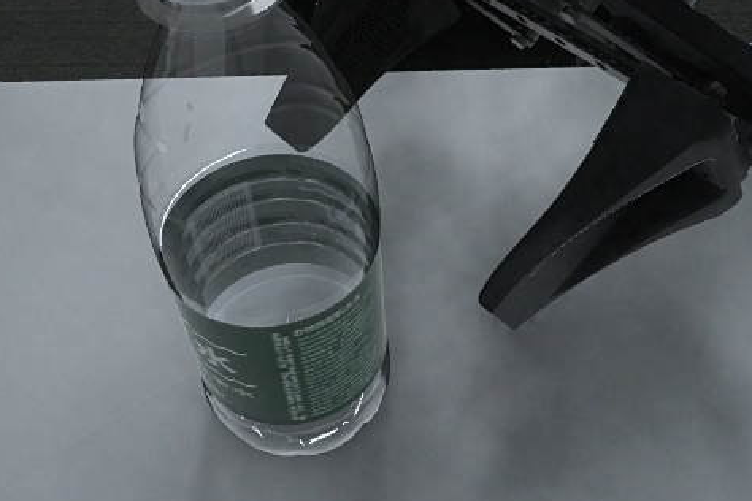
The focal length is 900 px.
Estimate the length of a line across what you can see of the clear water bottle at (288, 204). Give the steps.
True size ≈ 5.6 cm
Opposite edges: (147, 232), (377, 187)
Size in the image = √((377 − 147)² + (232 − 187)²) = 234 px
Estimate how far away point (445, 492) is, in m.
0.274
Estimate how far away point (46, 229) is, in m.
0.363
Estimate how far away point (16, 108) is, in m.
0.414
